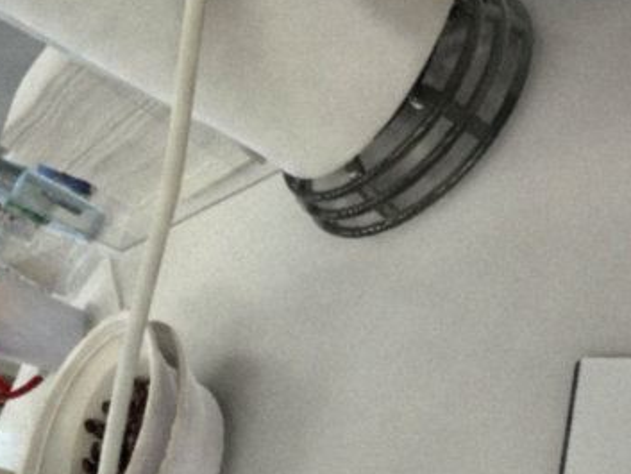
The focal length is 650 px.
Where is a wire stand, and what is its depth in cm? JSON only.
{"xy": [478, 126], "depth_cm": 30.8}
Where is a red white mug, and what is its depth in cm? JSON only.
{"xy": [50, 322], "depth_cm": 63.9}
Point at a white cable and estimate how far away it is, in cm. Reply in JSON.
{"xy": [120, 408], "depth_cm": 26.7}
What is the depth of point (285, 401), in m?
0.357
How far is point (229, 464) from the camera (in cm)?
37.4
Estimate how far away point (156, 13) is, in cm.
26.7
